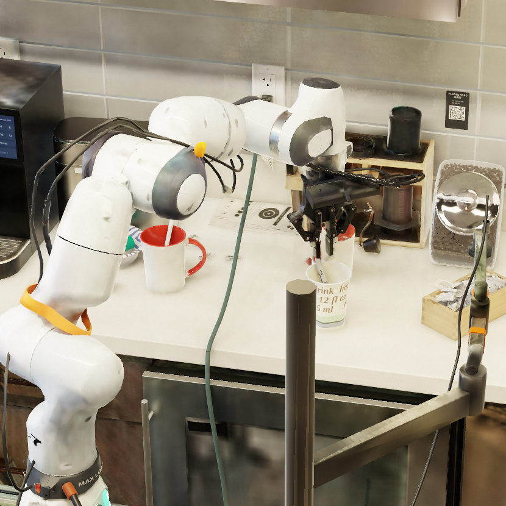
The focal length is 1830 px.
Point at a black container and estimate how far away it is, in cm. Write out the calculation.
Position in the image: (406, 123)
Endpoints: (403, 157), (404, 105)
Apparent size = sqrt((404 - 403)^2 + (157 - 105)^2) = 52 px
Real size: about 11.0 cm
Depth = focal length * real size / apparent size = 1830 * 11.0 / 52 = 387.1 cm
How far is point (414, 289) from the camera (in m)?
3.671
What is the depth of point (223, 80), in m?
3.858
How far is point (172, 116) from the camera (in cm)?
295.8
